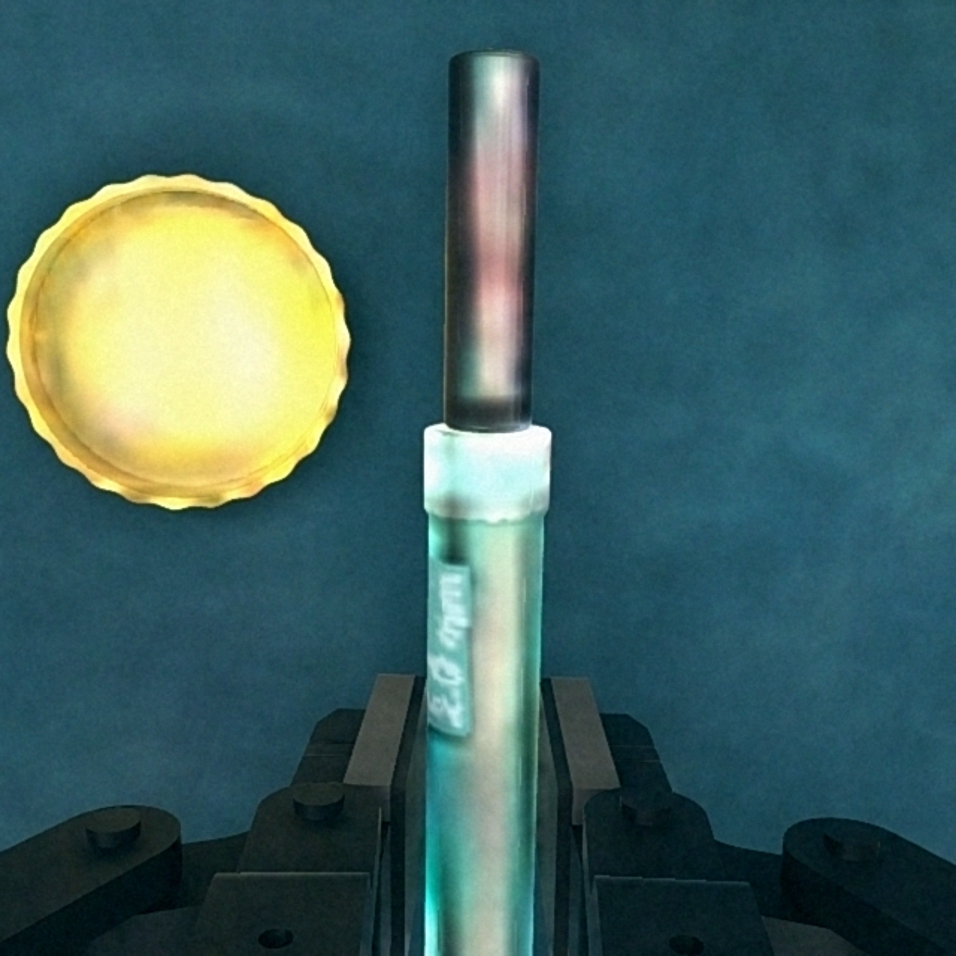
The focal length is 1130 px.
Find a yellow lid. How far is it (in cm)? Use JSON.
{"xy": [169, 312], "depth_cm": 17.0}
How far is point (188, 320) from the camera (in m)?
0.170
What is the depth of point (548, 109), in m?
0.176
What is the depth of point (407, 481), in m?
0.184
